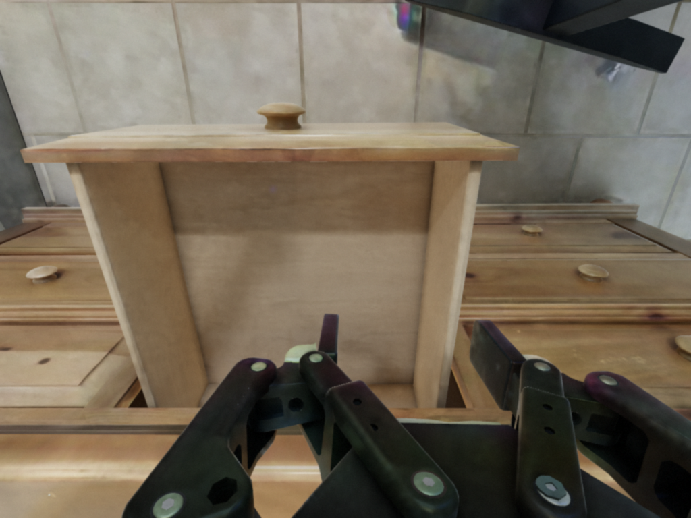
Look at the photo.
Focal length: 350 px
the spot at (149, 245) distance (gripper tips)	0.337 m
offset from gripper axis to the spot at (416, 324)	0.074 m right, then 0.149 m down
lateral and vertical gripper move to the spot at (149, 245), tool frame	0.248 m left, then 0.013 m down
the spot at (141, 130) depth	0.324 m
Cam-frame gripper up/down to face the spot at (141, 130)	Up
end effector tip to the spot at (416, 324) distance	0.347 m
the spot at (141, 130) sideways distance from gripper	0.217 m left
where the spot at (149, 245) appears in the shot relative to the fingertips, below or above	Above
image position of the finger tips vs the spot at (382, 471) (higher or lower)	Higher
